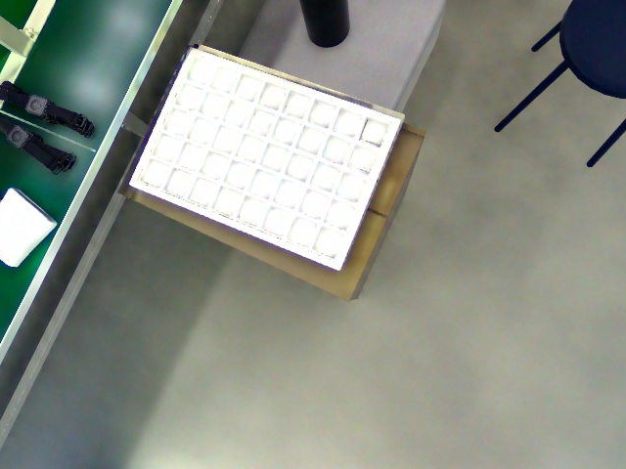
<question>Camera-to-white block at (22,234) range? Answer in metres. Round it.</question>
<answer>Somewhere near 0.9 m.</answer>
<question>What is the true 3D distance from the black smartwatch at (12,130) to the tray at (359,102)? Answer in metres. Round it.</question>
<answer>The distance is about 0.7 m.</answer>
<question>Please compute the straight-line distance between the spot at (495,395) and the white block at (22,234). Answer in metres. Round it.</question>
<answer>I'd say 1.4 m.</answer>
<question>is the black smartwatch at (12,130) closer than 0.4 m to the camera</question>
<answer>No</answer>
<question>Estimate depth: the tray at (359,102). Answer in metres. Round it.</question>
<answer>I'd estimate 1.0 m.</answer>
